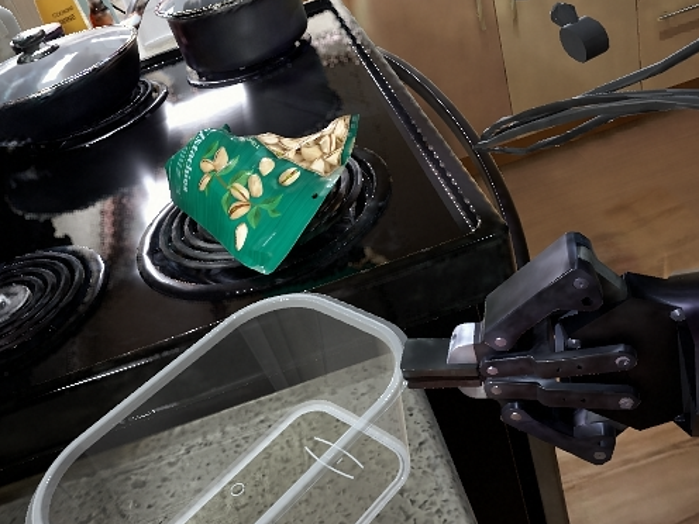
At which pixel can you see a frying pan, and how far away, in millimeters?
(51, 120), 894 millimeters

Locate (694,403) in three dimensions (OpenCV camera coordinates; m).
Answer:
(0.140, 0.058, 0.299)

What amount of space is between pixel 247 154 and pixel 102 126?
402 millimetres

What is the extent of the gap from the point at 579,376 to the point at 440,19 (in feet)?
6.016

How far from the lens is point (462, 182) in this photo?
0.573 meters

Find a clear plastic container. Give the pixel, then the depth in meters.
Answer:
(124, 517), 0.404 meters

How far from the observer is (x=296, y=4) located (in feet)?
3.106

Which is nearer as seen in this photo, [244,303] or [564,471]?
[244,303]

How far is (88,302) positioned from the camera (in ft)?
1.972

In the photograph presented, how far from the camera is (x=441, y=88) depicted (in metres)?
2.122

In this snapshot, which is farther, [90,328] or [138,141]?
[138,141]

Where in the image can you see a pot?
(224, 35)

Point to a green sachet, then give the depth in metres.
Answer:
[220, 179], 0.595 metres

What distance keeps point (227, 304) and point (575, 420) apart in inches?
10.96

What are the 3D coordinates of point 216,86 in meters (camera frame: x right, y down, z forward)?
(-0.175, -0.230, 0.952)

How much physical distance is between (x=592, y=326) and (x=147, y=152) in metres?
0.643

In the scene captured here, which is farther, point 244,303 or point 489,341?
point 244,303

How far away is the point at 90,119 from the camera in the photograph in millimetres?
924

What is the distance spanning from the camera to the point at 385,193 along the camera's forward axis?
0.608 meters

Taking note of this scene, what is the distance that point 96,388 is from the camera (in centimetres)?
51.0

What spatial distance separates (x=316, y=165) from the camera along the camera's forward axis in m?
0.579
